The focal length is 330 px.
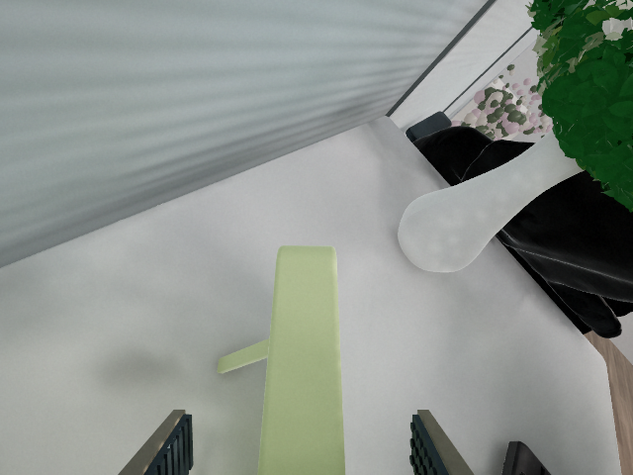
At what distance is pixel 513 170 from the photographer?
334mm

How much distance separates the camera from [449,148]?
0.614 metres

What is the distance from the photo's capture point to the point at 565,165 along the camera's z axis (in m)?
0.304

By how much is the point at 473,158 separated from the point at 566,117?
1.081ft

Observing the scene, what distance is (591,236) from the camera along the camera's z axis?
40.2 cm

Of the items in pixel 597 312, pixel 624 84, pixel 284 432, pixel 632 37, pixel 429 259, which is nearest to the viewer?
pixel 284 432

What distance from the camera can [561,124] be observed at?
27.5cm

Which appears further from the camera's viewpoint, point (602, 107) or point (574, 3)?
point (574, 3)

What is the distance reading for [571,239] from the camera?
0.427 metres

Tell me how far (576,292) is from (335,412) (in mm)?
621

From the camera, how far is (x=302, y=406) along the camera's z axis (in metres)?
0.110

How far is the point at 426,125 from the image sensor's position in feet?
3.726

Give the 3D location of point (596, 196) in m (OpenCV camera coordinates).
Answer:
(0.338, -0.050, 0.397)

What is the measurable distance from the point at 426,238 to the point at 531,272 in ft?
1.251

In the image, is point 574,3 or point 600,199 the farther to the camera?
point 600,199

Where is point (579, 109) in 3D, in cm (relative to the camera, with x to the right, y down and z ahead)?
(20.8, -10.2, 26.1)

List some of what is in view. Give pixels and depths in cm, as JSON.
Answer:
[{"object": "light green desk fan", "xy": [303, 419], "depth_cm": 10.8}, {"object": "white vase", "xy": [455, 218], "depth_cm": 36.6}]

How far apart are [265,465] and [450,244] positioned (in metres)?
0.326
